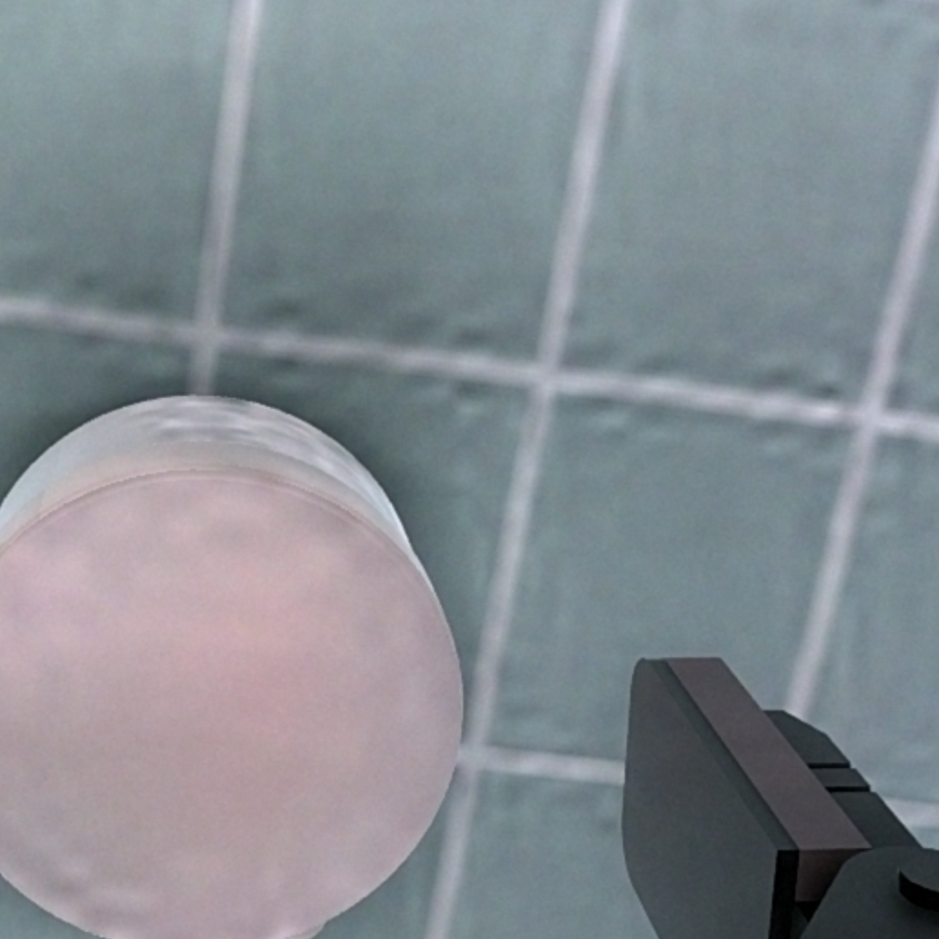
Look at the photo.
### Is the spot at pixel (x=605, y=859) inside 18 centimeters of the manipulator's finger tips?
Yes

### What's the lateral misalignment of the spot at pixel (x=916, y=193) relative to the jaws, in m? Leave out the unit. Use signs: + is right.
0.079

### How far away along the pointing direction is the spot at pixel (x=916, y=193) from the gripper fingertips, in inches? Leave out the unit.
1.7

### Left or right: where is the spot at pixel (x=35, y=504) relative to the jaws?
left

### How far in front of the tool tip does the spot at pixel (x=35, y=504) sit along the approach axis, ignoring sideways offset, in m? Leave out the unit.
0.016

